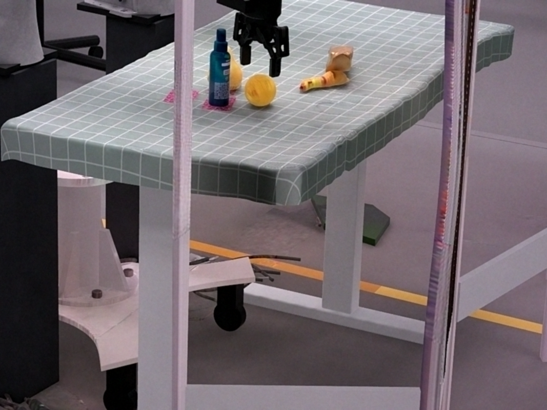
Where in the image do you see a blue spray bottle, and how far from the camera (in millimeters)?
(217,75), 3606 millimeters

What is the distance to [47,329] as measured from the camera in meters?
4.097

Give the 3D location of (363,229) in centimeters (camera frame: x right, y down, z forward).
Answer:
(24.7, 6.7, 506.2)

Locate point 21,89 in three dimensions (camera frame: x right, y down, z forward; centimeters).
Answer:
(-52.2, -23.9, 382.9)

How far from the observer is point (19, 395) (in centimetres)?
406.1

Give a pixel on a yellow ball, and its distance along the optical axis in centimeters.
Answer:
[256, 94], 361.3 centimeters

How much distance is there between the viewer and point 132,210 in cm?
439.4

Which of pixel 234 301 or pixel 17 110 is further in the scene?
pixel 234 301

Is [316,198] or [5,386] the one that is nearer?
[5,386]

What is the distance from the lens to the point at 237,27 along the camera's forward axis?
363.5cm

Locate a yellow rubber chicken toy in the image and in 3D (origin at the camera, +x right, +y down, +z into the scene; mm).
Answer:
(331,78), at (118, -257, 3768)

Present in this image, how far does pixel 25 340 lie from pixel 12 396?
135 millimetres

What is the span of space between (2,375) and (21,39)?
0.764m

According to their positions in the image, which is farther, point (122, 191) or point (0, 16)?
point (122, 191)

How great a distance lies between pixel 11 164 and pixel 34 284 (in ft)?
0.969

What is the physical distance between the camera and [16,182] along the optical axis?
3884 mm

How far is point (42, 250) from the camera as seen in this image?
4.017 metres

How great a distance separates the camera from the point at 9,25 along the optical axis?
12.474ft

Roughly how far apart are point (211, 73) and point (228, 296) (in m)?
0.938

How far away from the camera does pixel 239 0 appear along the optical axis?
3504mm
